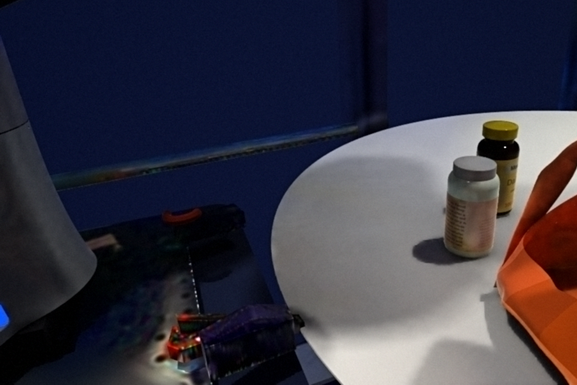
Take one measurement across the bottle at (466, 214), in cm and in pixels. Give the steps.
Physical span ≈ 5.0 cm
Edges: (445, 213), (496, 216)
Apparent span = √((496 − 445)² + (216 − 213)²) = 51 px
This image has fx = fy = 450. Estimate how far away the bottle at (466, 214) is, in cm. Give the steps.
Distance = focal length × physical span / apparent span = 450 × 5.0 / 51 = 44.1 cm
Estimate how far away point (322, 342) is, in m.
0.370
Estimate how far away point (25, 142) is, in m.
0.350
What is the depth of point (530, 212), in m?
0.386
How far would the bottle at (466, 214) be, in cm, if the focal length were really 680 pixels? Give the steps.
Distance = focal length × physical span / apparent span = 680 × 5.0 / 51 = 66.7 cm
